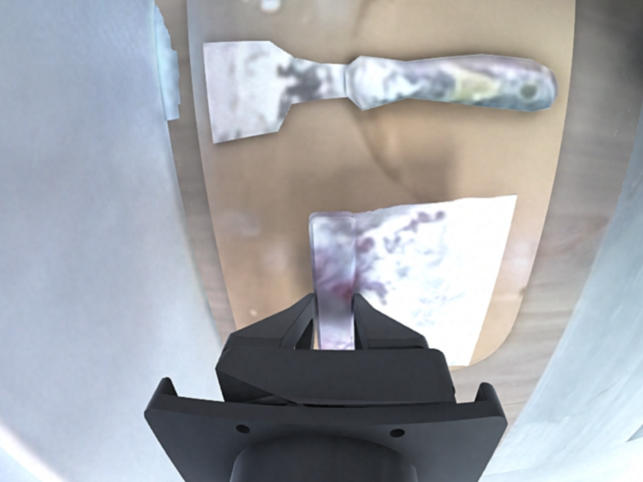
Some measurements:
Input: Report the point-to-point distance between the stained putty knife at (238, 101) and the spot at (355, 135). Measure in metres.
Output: Around 0.068 m.
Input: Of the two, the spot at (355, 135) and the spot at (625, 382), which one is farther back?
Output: The spot at (625, 382).
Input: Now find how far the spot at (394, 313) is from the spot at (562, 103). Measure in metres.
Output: Around 0.161 m.
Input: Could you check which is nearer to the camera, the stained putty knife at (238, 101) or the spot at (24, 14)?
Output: The spot at (24, 14).
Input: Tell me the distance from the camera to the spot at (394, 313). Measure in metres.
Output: Around 0.190 m.
